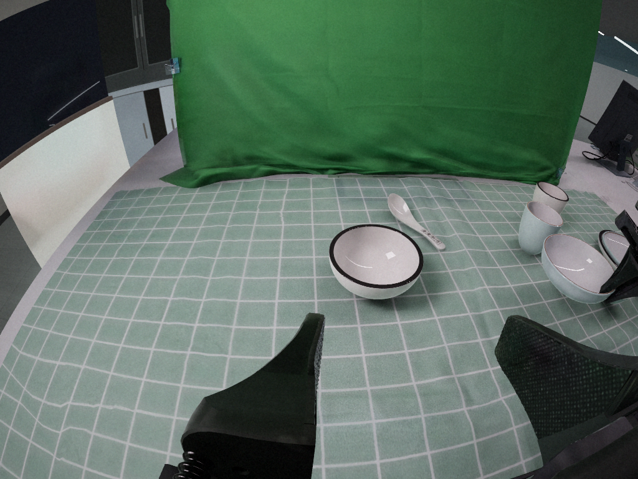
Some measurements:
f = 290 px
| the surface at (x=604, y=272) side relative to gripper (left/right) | Right |
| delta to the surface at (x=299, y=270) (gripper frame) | 0.078 metres to the left; 0.080 metres down; 0.260 metres forward |
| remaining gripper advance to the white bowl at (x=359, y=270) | 0.250 metres |
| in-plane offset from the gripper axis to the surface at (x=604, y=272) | 0.350 metres to the right; 0.050 metres down |
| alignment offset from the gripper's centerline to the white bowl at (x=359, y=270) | 0.001 metres to the right; 0.075 metres down |
